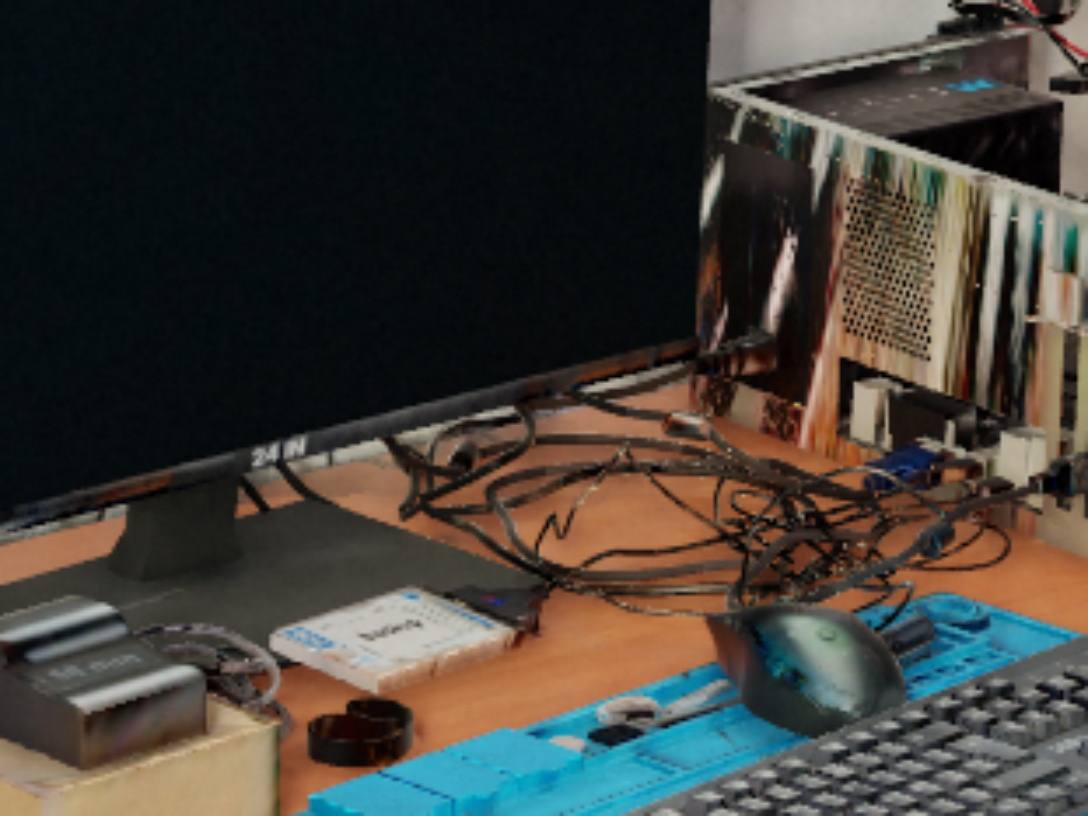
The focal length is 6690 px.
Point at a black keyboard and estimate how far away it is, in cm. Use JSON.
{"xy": [1075, 758], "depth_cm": 297.3}
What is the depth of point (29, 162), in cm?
303.7
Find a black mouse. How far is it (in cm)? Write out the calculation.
Pixel: (816, 681)
Edges: (735, 685), (879, 637)
Size in pixels = sqrt((879 - 735)^2 + (685 - 637)^2) = 152 px
True size: about 7.0 cm
Distance from the camera = focal length * true size / size in pixels = 6690 * 7.0 / 152 = 308.1 cm
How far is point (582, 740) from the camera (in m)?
3.026
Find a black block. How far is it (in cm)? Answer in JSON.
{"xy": [43, 681], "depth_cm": 286.7}
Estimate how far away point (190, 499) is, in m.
3.243
